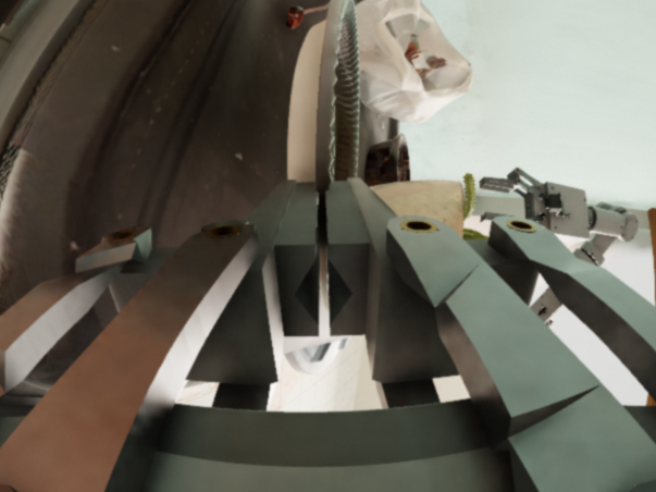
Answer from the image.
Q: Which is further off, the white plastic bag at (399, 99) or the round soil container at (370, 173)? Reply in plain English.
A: Seen from the camera, of the white plastic bag at (399, 99) and the round soil container at (370, 173) the further one is the round soil container.
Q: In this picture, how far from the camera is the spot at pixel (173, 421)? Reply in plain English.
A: The spot at pixel (173, 421) is at a depth of 2.1 cm.
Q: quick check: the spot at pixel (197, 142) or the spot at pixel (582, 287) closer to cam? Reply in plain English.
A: Between the spot at pixel (197, 142) and the spot at pixel (582, 287), the one closer to the camera is the spot at pixel (582, 287).
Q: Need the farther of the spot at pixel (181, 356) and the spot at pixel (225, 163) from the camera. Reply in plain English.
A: Of the spot at pixel (181, 356) and the spot at pixel (225, 163), the one sitting further away is the spot at pixel (225, 163).
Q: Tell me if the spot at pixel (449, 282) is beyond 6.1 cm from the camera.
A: no
